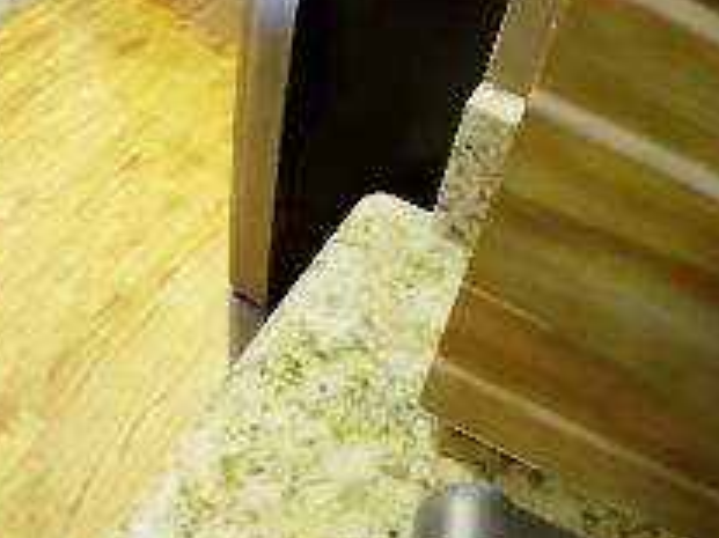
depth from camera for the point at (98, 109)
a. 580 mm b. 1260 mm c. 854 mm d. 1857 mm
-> d. 1857 mm
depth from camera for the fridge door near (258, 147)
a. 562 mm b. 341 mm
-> a. 562 mm
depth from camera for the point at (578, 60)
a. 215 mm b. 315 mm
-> a. 215 mm
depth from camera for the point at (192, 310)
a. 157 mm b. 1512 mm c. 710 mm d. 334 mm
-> b. 1512 mm
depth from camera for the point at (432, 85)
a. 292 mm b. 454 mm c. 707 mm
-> b. 454 mm
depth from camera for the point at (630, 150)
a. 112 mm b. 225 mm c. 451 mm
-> b. 225 mm
